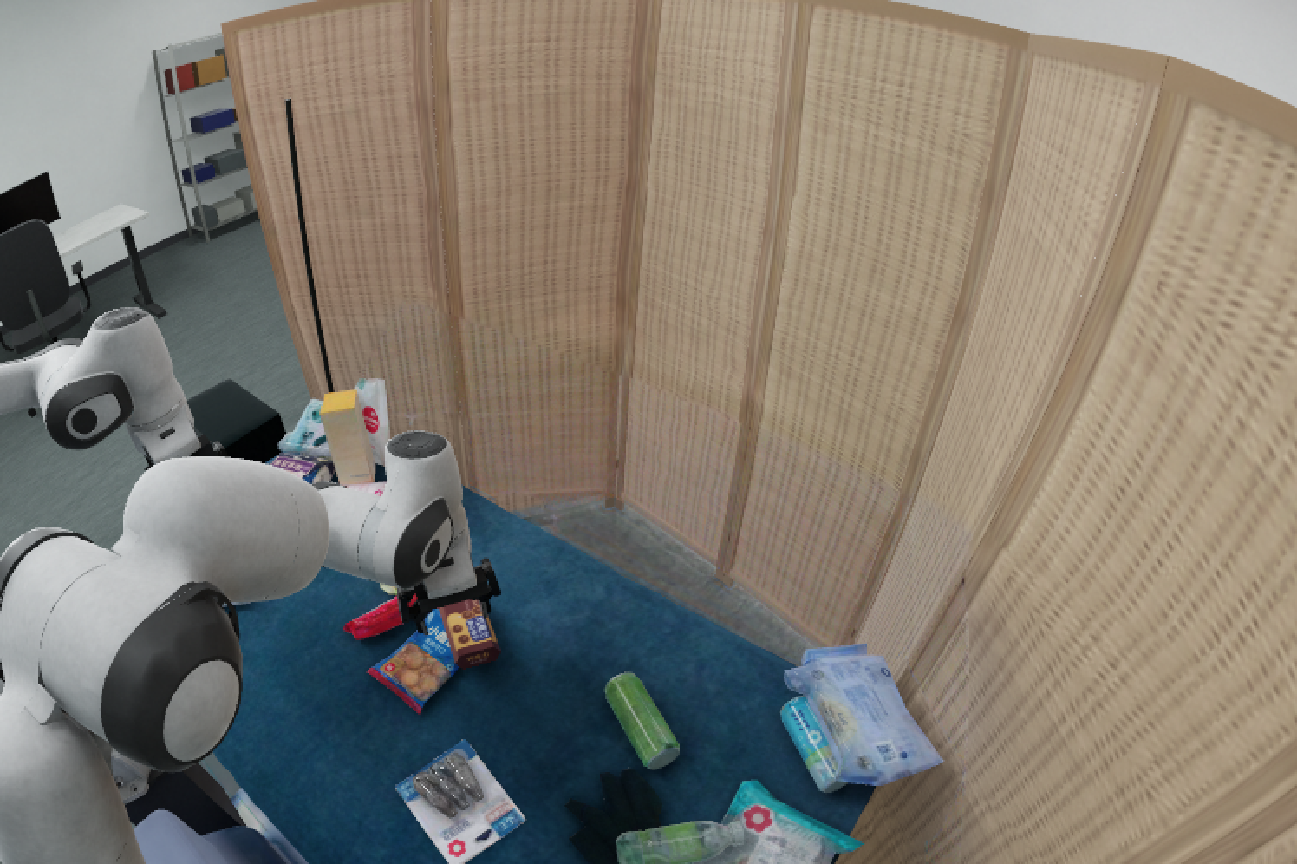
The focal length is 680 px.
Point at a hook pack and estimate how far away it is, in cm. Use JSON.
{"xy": [469, 821], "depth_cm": 85.0}
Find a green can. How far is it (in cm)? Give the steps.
Pixel: (630, 713)
Opposite edges: (615, 675), (667, 765)
Apparent size = √((667 − 615)² + (765 − 675)²) = 104 px
True size ≈ 15.3 cm
Distance = focal length × true size / apparent size = 680 × 15.3 / 104 = 100.0 cm
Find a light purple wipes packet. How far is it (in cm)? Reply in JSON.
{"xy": [847, 691], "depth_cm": 92.8}
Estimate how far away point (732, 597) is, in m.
2.141
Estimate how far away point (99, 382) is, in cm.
58.5
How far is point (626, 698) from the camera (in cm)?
94.8
